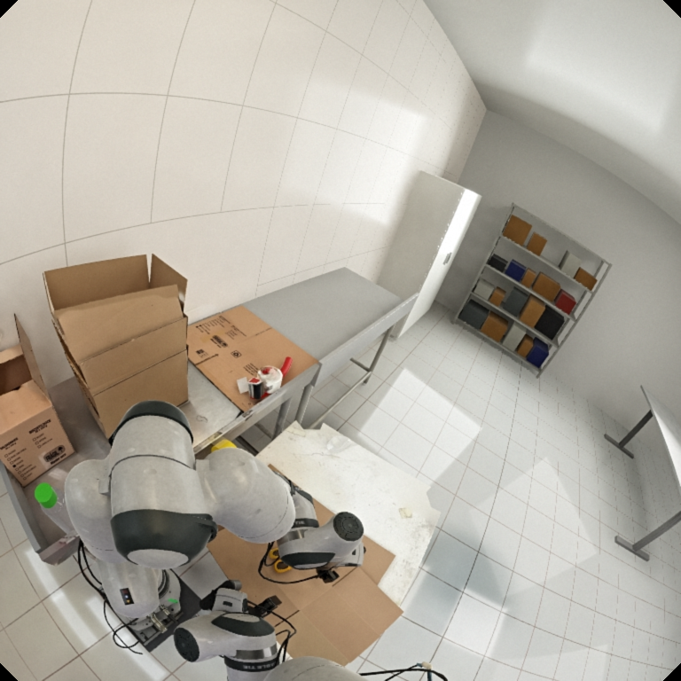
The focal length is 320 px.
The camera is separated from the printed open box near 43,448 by 61.0 centimeters.
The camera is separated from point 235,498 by 32.6 centimeters.
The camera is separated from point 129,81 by 56.5 centimeters.
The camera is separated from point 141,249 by 97.4 centimeters.
